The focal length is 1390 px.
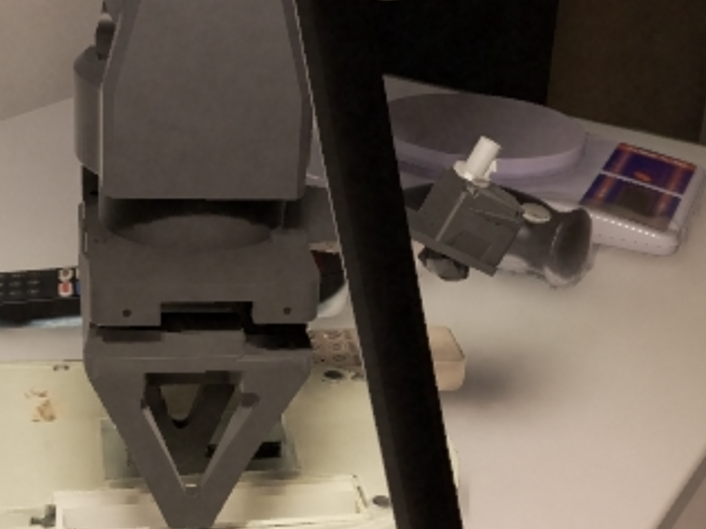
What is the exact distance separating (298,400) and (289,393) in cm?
15.8

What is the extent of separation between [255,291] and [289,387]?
4.1cm

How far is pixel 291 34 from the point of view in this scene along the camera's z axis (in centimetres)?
38.5

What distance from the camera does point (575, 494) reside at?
59.5cm

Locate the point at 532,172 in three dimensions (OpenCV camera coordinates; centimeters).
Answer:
(11.5, -5.8, 88.8)

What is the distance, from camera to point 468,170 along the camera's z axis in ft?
1.479

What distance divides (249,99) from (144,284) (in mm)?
59

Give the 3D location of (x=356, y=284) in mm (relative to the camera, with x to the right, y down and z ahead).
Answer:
(0, 1, 82)

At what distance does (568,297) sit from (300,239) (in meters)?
0.390

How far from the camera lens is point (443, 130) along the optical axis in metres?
0.924

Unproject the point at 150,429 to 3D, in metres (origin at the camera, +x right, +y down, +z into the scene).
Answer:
(-0.061, 0.051, 0.429)

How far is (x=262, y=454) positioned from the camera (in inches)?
22.11

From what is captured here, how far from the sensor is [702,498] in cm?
63.5

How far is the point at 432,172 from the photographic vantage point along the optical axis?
897 millimetres

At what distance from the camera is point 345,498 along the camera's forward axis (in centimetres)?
52.6

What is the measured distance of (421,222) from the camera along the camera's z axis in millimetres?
456
